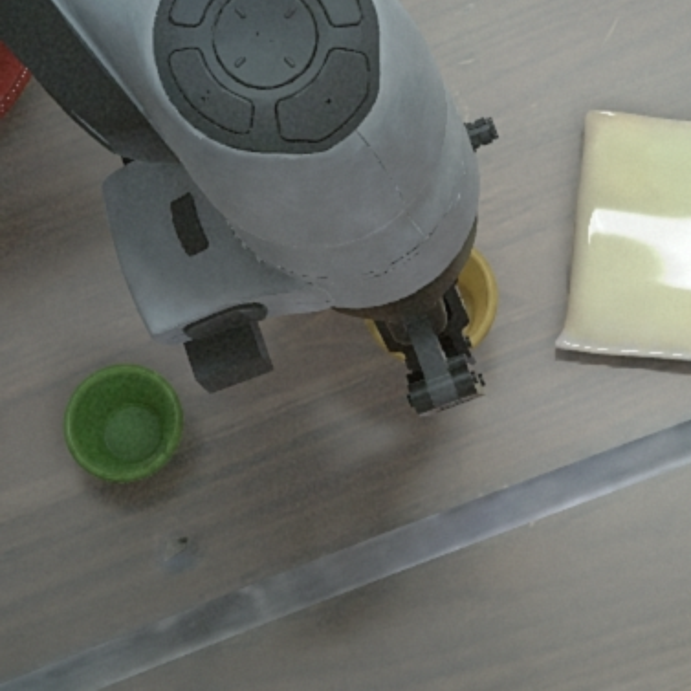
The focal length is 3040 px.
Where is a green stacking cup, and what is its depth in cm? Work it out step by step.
Position in the image: (107, 424)
Edge pixels: (64, 423), (182, 423)
Size in pixels = 182 - 64 = 118 px
Actual size ~ 5.0 cm
Distance = focal length * actual size / size in pixels = 3040 * 5.0 / 118 = 128.8 cm
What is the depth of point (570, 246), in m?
1.302
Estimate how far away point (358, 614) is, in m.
1.271
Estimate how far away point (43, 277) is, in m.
1.319
